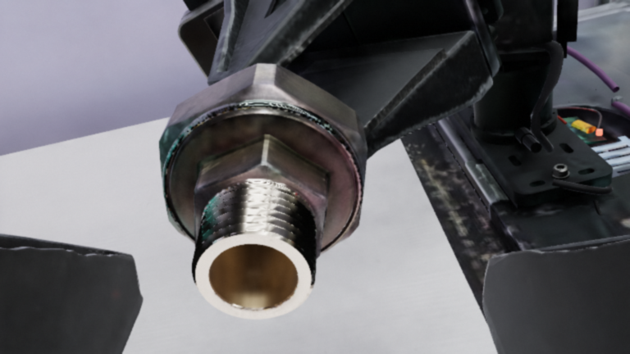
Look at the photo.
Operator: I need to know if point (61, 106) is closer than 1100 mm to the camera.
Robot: yes
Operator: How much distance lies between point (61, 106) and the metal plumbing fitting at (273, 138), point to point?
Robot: Roughly 743 mm in a straight line.
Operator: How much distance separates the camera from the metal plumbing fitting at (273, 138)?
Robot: 97 mm from the camera.
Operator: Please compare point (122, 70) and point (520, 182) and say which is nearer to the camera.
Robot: point (520, 182)
